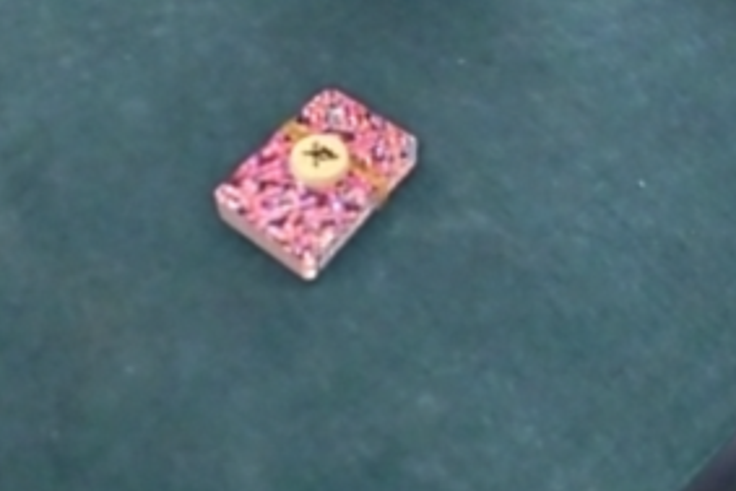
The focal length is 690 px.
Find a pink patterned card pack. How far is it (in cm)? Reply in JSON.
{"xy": [302, 216], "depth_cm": 29.3}
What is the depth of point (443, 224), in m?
0.313
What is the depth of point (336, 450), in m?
0.253
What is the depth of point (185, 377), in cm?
26.6
